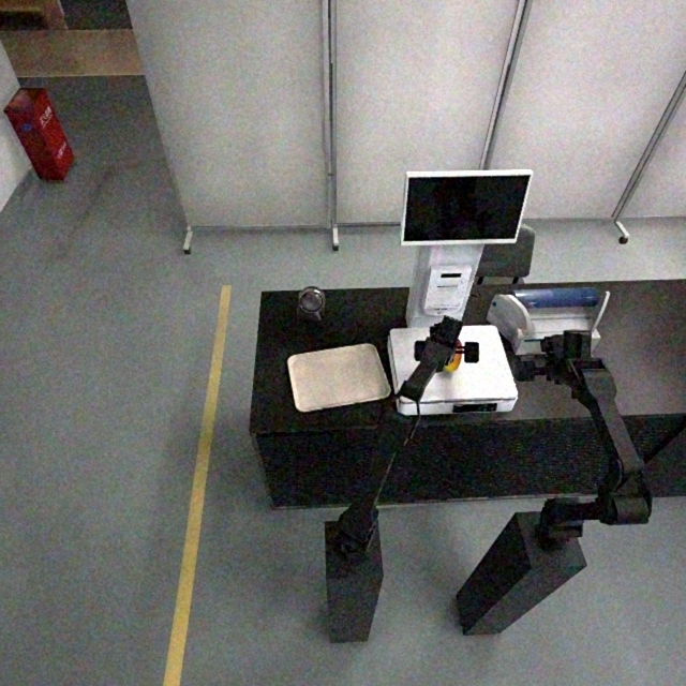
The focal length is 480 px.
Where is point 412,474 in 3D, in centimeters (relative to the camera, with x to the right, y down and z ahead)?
(25.5, 48.5, 176.4)

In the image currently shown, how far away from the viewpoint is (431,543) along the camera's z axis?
2.036 metres

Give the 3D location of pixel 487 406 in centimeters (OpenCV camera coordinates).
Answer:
(44.2, 19.6, 146.4)

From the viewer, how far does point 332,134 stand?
9.404 feet

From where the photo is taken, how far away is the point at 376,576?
45.60 inches

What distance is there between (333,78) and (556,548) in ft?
8.232

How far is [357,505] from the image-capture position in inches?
43.66

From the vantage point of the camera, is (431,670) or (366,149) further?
(366,149)

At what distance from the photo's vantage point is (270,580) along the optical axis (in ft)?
6.354

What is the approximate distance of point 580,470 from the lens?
5.940ft

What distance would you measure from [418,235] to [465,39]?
5.817 ft

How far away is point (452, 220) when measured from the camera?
1.376 m

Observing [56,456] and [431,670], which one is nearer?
[431,670]

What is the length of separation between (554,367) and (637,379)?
701 mm

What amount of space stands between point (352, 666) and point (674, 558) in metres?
1.409

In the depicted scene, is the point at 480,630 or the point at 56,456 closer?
the point at 480,630

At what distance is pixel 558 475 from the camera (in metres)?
1.838
